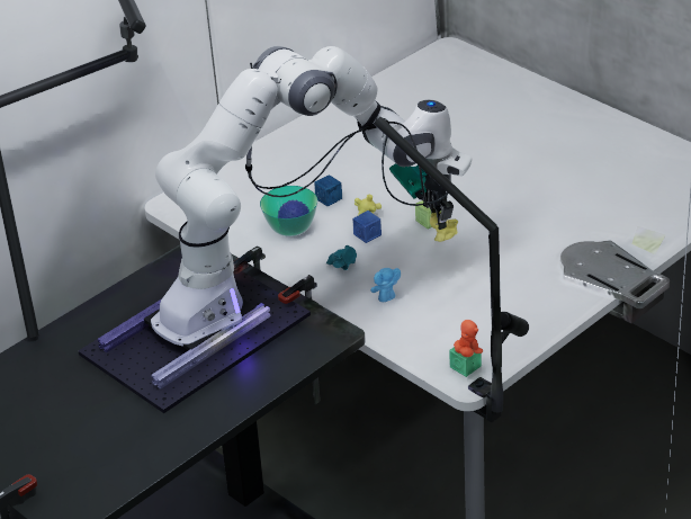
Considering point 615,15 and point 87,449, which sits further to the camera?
point 615,15

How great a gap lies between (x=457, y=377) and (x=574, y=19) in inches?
52.59

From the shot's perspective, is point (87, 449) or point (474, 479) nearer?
point (87, 449)

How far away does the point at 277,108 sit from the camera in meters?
4.859

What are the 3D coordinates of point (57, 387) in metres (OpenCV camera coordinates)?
(-0.652, 0.291, 3.870)

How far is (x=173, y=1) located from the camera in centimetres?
440.5

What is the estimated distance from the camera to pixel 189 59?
453.1cm

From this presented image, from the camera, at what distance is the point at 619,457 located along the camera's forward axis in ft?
15.735

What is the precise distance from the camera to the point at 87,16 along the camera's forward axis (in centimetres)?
422.0

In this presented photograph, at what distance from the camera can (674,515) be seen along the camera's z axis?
4608 millimetres

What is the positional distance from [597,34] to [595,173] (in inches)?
17.29

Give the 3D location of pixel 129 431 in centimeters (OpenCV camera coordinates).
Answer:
(-47.2, 37.7, 374.1)

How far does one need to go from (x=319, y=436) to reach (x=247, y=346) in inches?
41.83

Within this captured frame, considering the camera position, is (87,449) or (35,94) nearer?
(87,449)

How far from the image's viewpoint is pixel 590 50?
4.844 m

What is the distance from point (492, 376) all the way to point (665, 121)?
1.228m

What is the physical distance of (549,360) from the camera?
5.144 metres
